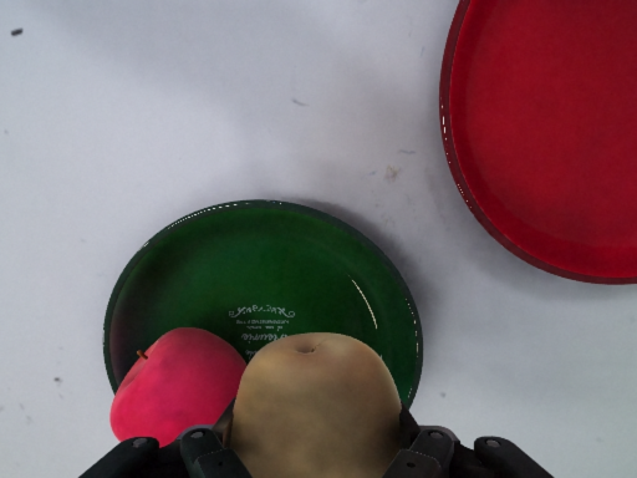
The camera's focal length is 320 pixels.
How far does the surface at x=329, y=49 lie from the point of view of this shot?
Answer:
21.5 centimeters
How far do you reckon the surface at x=580, y=4 is from the surface at x=329, y=49?
Answer:
16.2 centimeters
Estimate the camera's range to the surface at x=9, y=191.
Answer:
23.6 centimeters
Distance from the surface at x=9, y=191 to the surface at x=382, y=173?
Answer:
27.2 centimeters
The surface at x=390, y=147 — depth?
Answer:
22.8 centimeters
how far away is the surface at x=390, y=147 from the surface at x=628, y=214
Answer:
18.2 centimeters
What's the camera depth reading for the surface at x=497, y=125?
Answer:
22.3 centimeters
how far away is the surface at x=580, y=4 from the camera in this shot
Answer:
20.6 centimeters
